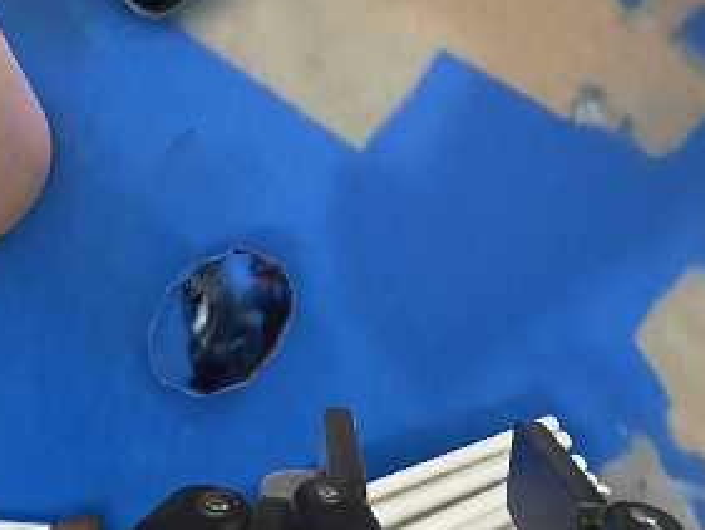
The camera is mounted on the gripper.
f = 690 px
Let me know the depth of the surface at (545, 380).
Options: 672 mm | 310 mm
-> 310 mm
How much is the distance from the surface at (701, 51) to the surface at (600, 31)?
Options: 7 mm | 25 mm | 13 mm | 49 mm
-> 49 mm
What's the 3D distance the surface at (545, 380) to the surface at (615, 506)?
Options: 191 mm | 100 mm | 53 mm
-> 191 mm
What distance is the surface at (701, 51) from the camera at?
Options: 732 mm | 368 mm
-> 368 mm
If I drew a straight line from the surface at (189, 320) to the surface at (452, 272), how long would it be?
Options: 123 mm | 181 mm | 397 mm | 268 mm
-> 123 mm
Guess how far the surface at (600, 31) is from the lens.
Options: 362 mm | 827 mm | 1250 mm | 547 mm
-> 362 mm
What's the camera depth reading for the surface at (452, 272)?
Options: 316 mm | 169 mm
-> 316 mm
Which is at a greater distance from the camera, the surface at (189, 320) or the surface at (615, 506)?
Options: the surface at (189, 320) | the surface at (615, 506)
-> the surface at (189, 320)
